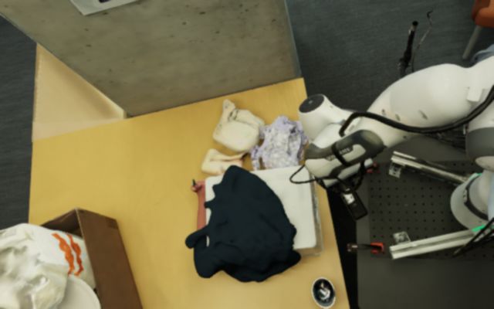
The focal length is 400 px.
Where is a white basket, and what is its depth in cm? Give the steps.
Location: (299, 209)
Edges: (278, 168), (322, 248)
Apparent size = √((322 - 278)² + (248 - 168)²) = 91 px
Physical size ≈ 32.1 cm
Distance = focal length × physical size / apparent size = 400 × 32.1 / 91 = 141.1 cm
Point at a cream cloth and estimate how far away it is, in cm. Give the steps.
Location: (245, 129)
Edges: (220, 119), (259, 140)
Apparent size = √((259 - 220)² + (140 - 119)²) = 44 px
Physical size ≈ 17.1 cm
Distance = focal length × physical size / apparent size = 400 × 17.1 / 44 = 155.5 cm
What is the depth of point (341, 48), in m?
2.418
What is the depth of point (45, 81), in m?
1.921
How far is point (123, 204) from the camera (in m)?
1.622
